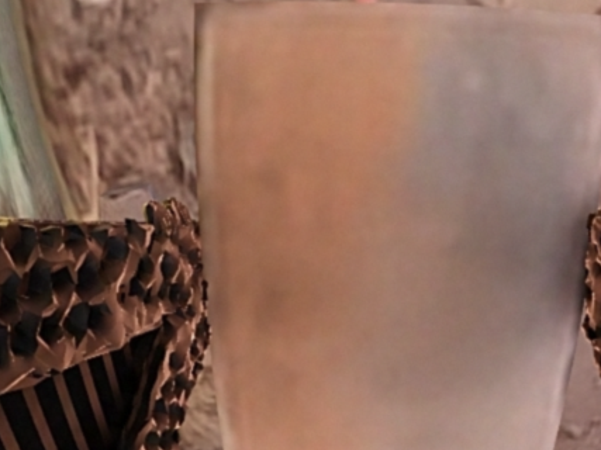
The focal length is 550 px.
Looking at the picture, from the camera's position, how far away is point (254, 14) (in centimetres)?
7.1

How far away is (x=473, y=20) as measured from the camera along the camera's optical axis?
0.228 ft

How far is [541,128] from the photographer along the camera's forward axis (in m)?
0.07

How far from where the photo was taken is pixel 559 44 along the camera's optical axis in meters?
0.07

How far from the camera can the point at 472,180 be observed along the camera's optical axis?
7.6 centimetres

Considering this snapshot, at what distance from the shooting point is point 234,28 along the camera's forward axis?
0.07 m

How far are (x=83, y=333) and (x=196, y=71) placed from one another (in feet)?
0.13

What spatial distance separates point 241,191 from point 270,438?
0.146 feet

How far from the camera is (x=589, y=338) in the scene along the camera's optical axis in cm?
7.6

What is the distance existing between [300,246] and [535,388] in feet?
0.16

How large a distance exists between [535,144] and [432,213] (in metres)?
0.02

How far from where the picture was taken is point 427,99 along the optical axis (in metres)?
0.07

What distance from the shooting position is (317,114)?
75 millimetres

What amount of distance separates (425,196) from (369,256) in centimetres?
1.2

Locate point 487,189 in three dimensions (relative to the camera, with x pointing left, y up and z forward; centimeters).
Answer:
(-2.7, 0.5, 7.7)

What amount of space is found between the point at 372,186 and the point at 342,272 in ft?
0.04

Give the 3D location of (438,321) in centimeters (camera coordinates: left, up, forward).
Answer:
(-2.1, -1.5, 8.4)

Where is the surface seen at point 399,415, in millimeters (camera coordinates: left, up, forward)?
(-16, -33, 90)
